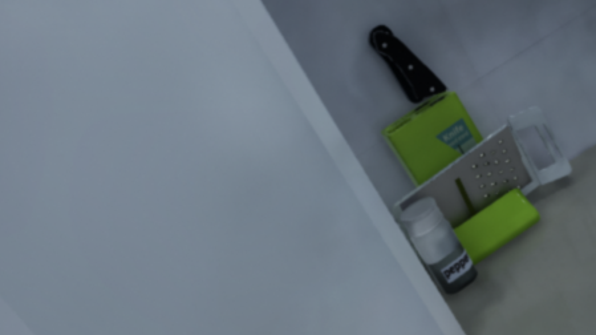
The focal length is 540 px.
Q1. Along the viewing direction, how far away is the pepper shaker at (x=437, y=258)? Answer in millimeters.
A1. ~674 millimeters.

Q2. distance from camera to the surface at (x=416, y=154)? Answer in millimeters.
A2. ~737 millimeters.

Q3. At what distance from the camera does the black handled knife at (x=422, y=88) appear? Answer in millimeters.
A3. ~728 millimeters.

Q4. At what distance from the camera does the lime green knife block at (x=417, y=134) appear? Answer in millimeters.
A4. ~734 millimeters.

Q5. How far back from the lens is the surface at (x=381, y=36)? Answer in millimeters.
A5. ~709 millimeters.

